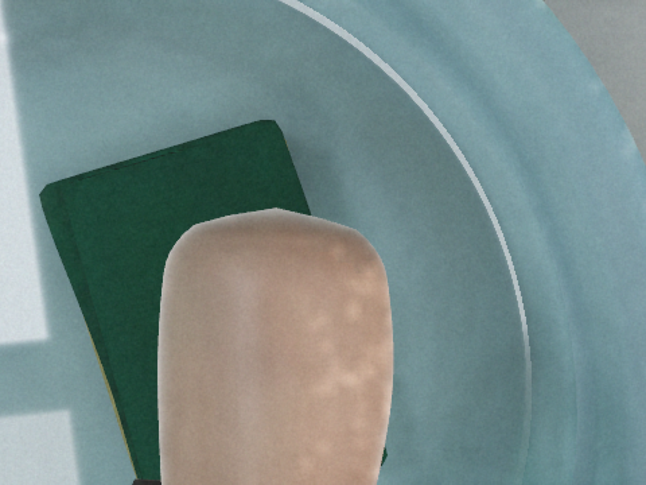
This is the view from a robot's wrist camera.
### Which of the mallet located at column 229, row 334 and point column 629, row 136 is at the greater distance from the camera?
point column 629, row 136

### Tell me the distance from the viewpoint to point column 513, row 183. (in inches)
8.4 inches

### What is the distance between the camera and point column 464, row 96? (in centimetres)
20.8 centimetres

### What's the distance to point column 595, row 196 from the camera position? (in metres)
0.192 metres

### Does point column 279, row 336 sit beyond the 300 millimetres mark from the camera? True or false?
false

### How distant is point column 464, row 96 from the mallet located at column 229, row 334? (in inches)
4.1 inches

